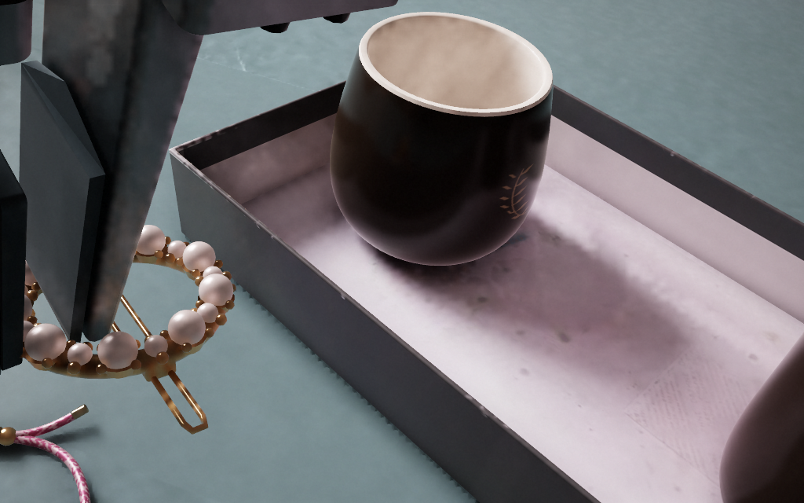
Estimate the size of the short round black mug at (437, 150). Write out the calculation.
Physical span ≈ 10.0 cm
Endpoints: (415, 263), (465, 15)
Span in the image = sqrt((465 - 415)^2 + (263 - 15)^2) = 253 px
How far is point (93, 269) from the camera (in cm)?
11.3
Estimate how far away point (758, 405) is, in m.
0.235
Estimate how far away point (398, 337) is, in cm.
23.4
